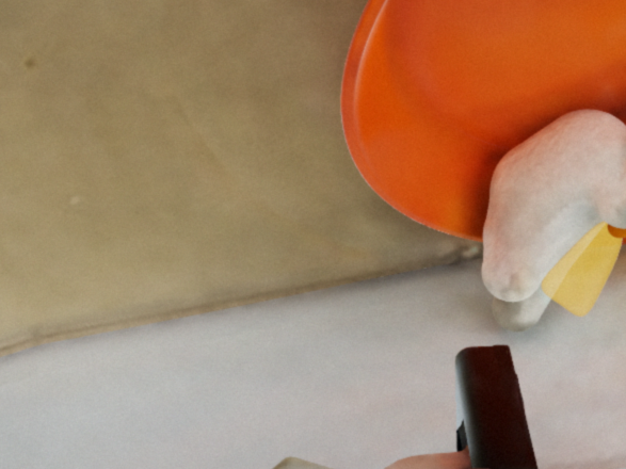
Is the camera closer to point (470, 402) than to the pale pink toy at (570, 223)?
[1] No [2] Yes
[2]
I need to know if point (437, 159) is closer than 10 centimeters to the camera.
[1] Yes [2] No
[2]
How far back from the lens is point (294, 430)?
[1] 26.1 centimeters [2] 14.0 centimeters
[1]
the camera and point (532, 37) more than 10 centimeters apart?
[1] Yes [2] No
[1]
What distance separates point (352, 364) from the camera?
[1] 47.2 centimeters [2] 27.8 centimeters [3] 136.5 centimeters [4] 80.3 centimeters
[2]
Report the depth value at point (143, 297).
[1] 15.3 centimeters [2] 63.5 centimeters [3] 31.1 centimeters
[3]
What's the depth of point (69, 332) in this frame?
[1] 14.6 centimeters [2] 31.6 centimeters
[2]
